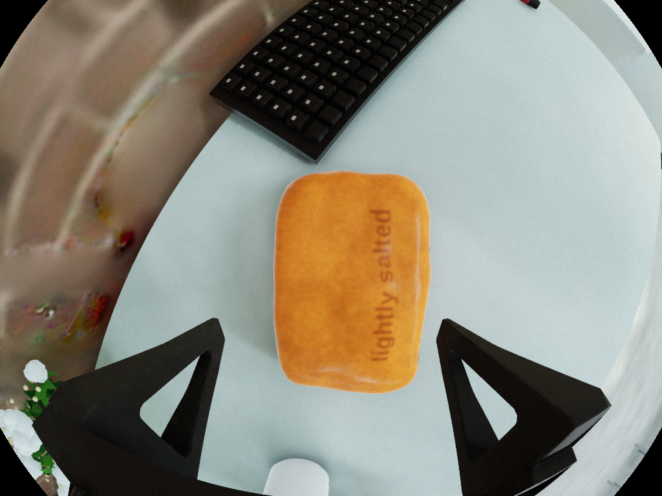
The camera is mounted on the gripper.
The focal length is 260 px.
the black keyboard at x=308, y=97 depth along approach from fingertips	15cm
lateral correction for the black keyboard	left
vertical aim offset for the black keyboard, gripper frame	11cm up
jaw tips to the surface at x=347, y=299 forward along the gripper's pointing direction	3cm
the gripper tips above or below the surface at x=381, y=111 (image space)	below
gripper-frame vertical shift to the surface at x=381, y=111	10cm up
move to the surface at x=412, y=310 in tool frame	5cm to the right / 1cm down / 3cm forward
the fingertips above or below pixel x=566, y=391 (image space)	above
